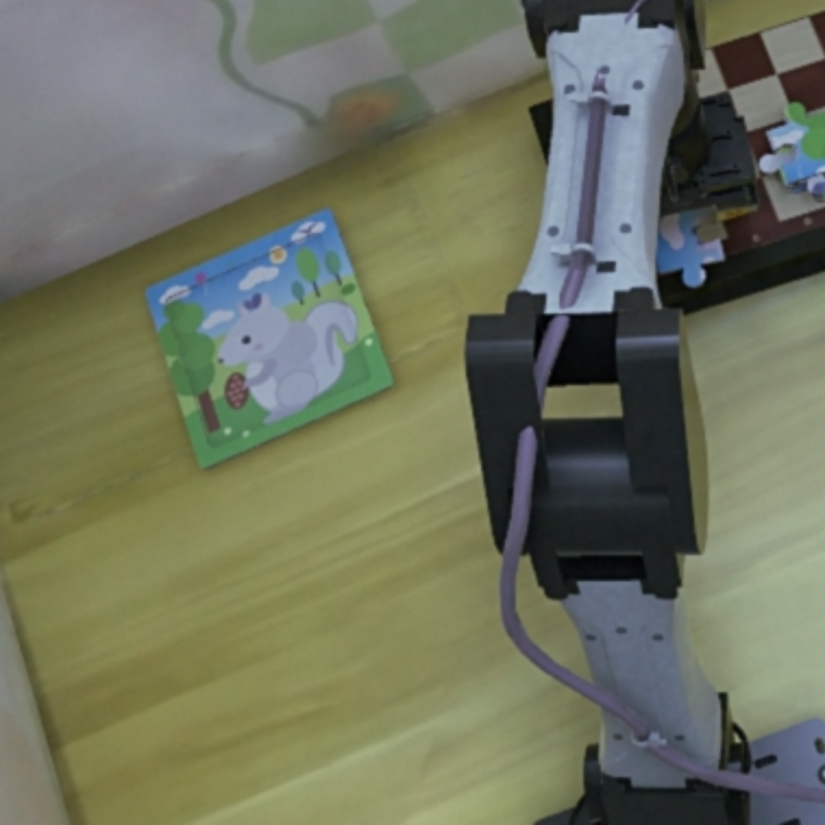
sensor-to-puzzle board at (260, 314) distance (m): 1.22
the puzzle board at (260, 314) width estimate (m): 0.15
